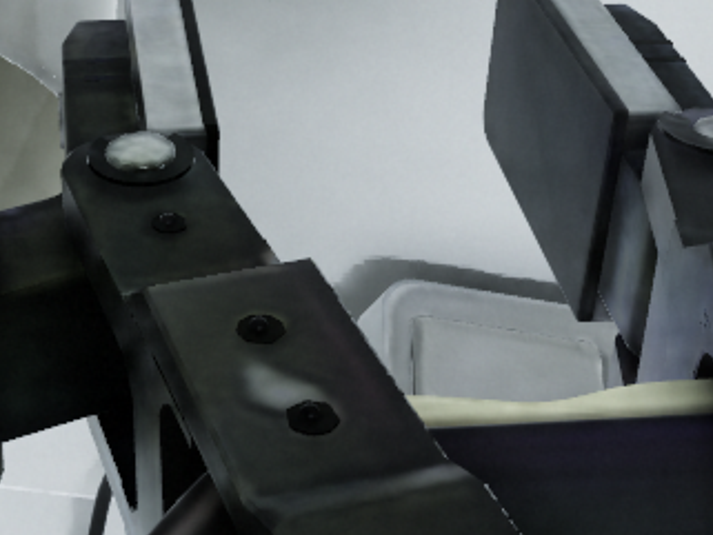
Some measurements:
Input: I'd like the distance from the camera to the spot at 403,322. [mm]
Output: 458 millimeters
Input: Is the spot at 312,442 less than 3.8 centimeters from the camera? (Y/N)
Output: N
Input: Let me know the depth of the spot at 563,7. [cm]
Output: 15.7 centimeters
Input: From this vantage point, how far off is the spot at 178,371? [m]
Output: 0.096 meters
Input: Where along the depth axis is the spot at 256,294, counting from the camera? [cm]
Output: 10.2 centimeters
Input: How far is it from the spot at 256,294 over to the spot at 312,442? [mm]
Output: 15 millimeters
